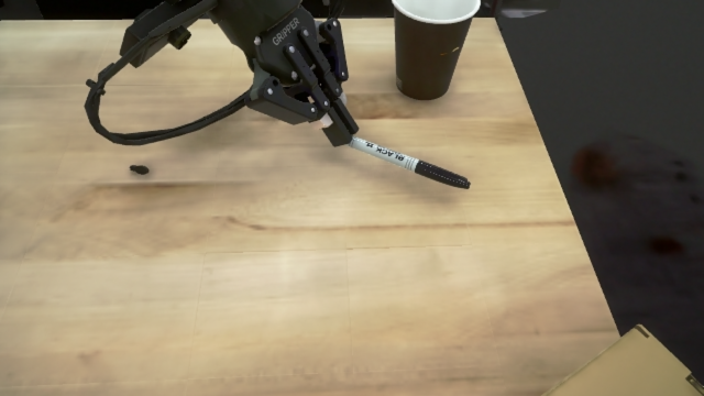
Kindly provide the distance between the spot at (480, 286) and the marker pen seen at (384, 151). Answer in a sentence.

Taking depth into account, the spot at (480, 286) and the marker pen seen at (384, 151) are 15.0 cm apart.

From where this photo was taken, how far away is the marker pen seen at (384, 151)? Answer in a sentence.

The distance between the camera and the marker pen seen at (384, 151) comes out to 51.8 cm.

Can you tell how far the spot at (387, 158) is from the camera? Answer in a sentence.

The image puts the spot at (387, 158) at a depth of 51.7 cm.

